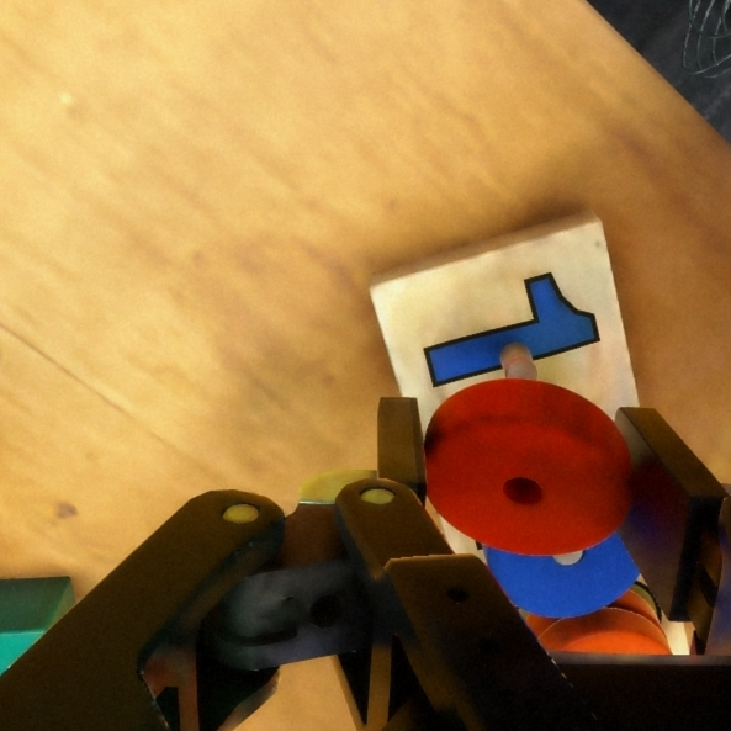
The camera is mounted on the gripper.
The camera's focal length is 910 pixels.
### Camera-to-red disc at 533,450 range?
I'd say 0.150 m.

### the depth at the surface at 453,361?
Roughly 0.209 m from the viewpoint.

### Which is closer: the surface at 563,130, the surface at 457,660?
The surface at 457,660 is closer.

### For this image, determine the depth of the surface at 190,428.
0.229 m or so.

